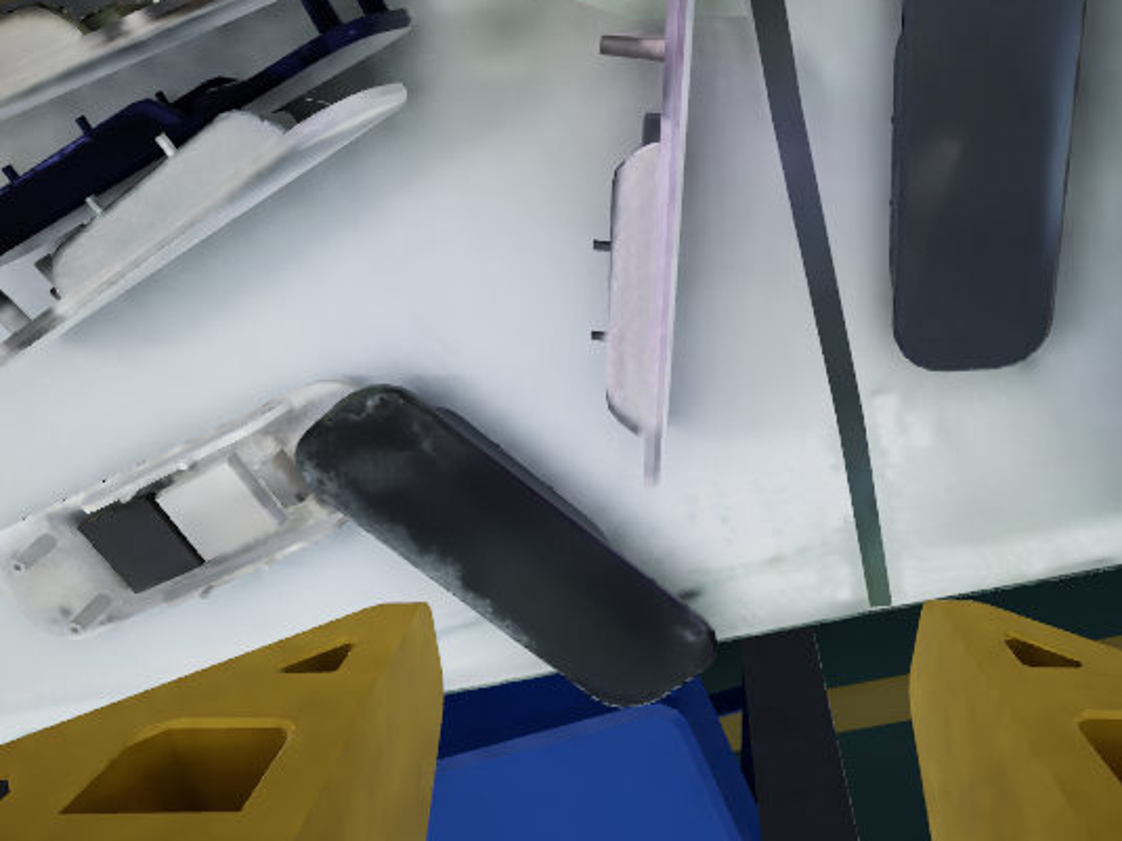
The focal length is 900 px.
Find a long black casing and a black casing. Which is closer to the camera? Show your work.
Long black casing: pixel (1022, 57), depth ≈ 15.5 cm
Black casing: pixel (596, 623), depth ≈ 20.1 cm
Compare the depths: 15.5 < 20.1
Closer: long black casing
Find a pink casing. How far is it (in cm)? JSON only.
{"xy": [640, 403], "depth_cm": 16.2}
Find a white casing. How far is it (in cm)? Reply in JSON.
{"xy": [173, 187], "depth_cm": 14.8}
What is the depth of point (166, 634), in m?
0.221
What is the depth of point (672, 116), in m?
0.142
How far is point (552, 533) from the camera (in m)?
0.194
